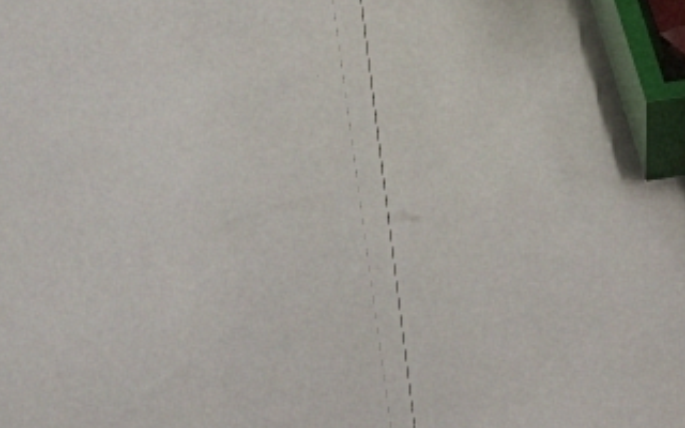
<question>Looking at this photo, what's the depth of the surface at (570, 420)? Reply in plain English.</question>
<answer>Estimated at 77.8 cm.</answer>
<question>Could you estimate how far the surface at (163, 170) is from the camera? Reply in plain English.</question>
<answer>Estimated at 87.1 cm.</answer>
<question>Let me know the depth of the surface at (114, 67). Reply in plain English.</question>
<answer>Approximately 91.0 cm.</answer>
